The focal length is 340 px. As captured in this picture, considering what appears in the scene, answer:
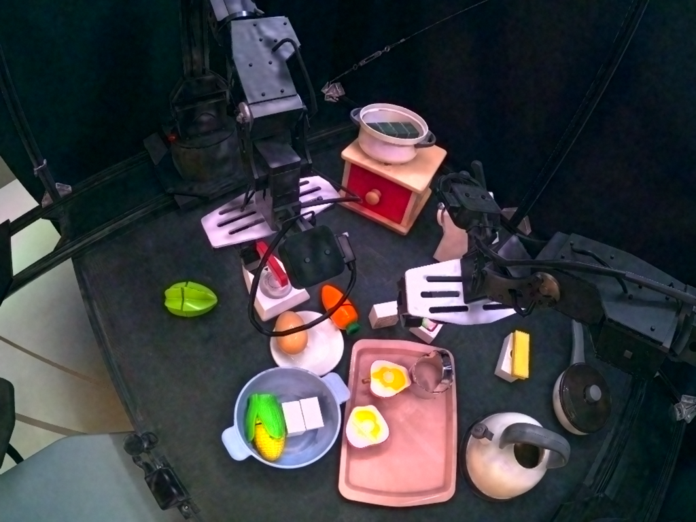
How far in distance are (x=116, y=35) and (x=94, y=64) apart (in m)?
0.073

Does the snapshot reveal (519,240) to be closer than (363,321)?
Yes

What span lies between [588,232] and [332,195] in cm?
50.0

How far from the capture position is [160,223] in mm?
546

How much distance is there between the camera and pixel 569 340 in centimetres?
52.6

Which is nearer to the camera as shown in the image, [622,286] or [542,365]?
[622,286]

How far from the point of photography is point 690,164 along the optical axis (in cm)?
33.0

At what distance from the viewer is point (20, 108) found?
0.357m

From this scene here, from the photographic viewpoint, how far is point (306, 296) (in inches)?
19.39

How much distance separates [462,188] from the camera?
33.5 cm

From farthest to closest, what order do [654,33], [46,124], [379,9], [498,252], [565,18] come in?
1. [379,9]
2. [46,124]
3. [565,18]
4. [654,33]
5. [498,252]

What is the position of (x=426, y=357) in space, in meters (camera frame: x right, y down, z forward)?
(0.106, 0.130, 0.444)

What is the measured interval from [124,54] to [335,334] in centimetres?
64.1

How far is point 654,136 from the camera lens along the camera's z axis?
0.363 m

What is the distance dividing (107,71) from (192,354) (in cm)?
53.5

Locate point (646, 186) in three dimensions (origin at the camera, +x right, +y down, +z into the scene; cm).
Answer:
(49.5, -12.4, 41.1)

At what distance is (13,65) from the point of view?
30.8cm
